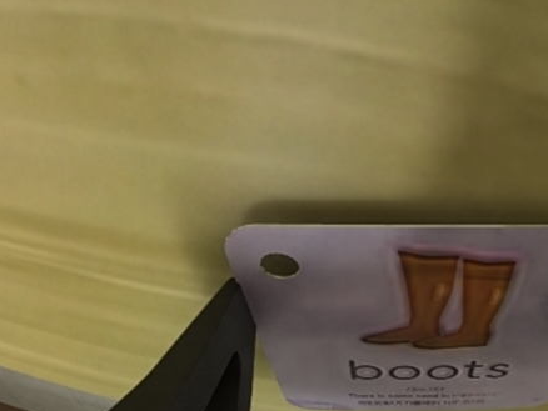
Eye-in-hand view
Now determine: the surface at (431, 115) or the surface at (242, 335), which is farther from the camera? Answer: surface at (242, 335)
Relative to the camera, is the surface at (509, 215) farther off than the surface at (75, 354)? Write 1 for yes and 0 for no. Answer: 0
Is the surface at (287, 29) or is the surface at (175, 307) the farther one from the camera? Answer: surface at (175, 307)
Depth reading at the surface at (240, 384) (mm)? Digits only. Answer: 98
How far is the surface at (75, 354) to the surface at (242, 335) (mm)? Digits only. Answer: 96
